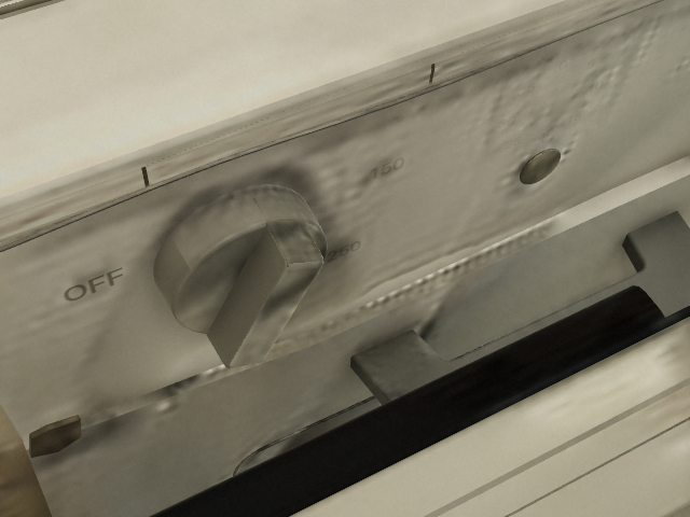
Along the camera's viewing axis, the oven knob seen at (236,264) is 21 centimetres out.
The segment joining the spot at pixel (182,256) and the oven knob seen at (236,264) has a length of 1 centimetre.
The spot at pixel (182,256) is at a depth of 20 centimetres.
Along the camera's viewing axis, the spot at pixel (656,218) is 31 centimetres out.
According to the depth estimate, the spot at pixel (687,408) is 12 centimetres from the camera.
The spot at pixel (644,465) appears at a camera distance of 12 centimetres.
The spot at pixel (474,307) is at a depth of 30 centimetres.
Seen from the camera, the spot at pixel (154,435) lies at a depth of 26 centimetres.
